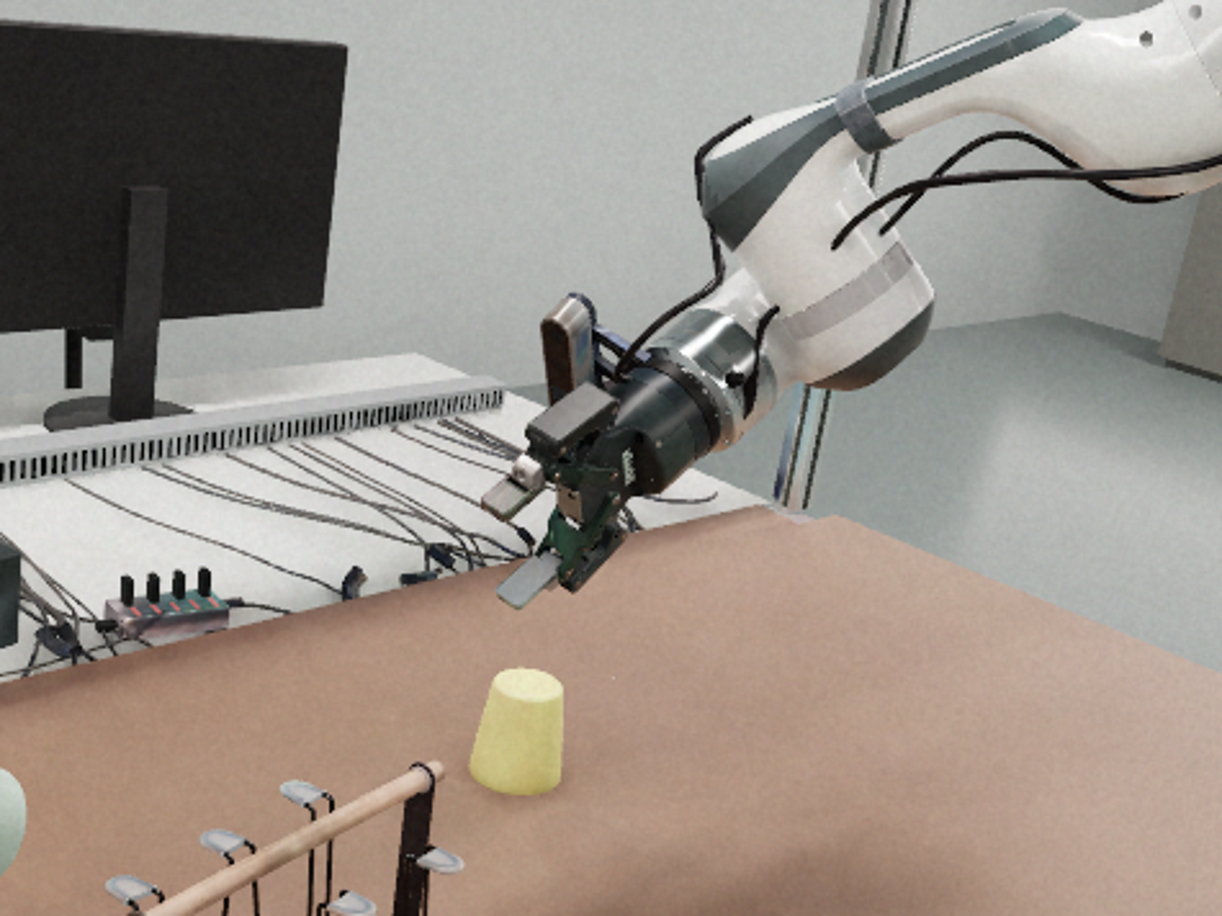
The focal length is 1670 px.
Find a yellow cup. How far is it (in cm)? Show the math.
Pixel: (533, 760)
Endpoints: (513, 794), (521, 669)
Apparent span = sqrt((521 - 513)^2 + (794 - 669)^2) = 125 px
Actual span: about 10.1 cm
Depth = focal length * actual span / apparent span = 1670 * 10.1 / 125 = 134.9 cm
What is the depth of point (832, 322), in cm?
106.2
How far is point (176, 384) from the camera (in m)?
2.280
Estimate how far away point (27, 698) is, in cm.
137.4
